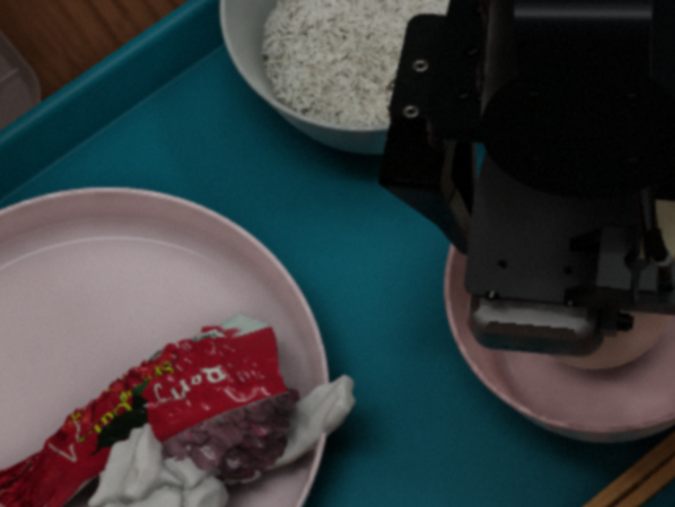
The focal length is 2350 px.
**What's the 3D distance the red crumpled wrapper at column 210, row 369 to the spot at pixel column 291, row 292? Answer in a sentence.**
The direct distance between the red crumpled wrapper at column 210, row 369 and the spot at pixel column 291, row 292 works out to 5.6 cm.

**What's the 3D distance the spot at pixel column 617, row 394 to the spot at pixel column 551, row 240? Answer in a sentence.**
The direct distance between the spot at pixel column 617, row 394 and the spot at pixel column 551, row 240 works out to 18.9 cm.

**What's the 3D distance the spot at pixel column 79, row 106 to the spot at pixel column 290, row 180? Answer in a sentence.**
The direct distance between the spot at pixel column 79, row 106 and the spot at pixel column 290, row 180 works out to 9.0 cm.

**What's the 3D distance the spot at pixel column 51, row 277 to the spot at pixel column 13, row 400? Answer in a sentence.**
The direct distance between the spot at pixel column 51, row 277 and the spot at pixel column 13, row 400 works out to 5.2 cm.

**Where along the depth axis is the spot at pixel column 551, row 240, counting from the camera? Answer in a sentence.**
The spot at pixel column 551, row 240 lies at roughly 70.8 cm from the camera.

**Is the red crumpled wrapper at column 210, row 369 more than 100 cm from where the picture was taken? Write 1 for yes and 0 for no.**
0

